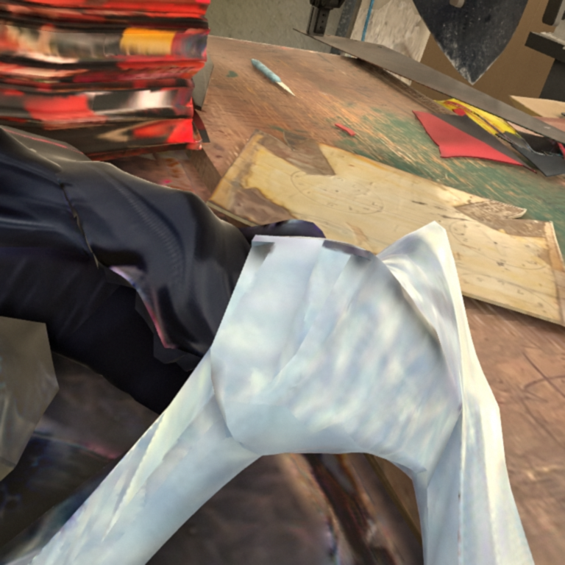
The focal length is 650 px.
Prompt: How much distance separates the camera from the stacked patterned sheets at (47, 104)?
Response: 38.4 centimeters.

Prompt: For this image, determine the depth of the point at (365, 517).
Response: 23.7 centimeters.

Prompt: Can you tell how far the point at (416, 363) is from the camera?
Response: 14.5 centimeters.

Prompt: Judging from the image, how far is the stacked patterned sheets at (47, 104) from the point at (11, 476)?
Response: 24.2 centimeters.

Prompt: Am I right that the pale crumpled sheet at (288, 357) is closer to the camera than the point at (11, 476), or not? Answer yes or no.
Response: Yes.

